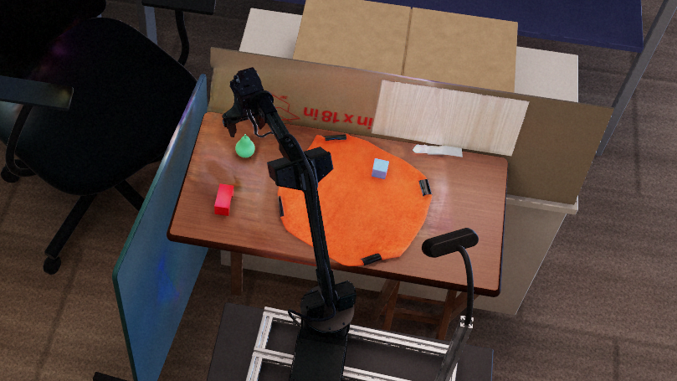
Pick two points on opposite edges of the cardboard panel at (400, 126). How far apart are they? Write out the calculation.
Physical size ~ 82.5 cm
Opposite edges: (210, 97), (593, 156)
Size in pixels = sqrt((593 - 210)**2 + (156 - 97)**2) = 388 px
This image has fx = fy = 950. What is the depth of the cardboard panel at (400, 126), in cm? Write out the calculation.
Depth = focal length * physical size / size in pixels = 950 * 82.5 / 388 = 202.0 cm
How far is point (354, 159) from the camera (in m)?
2.021
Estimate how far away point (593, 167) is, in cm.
290.0
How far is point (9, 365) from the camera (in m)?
2.507
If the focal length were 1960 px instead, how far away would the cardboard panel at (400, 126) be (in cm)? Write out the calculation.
Depth = focal length * physical size / size in pixels = 1960 * 82.5 / 388 = 416.8 cm
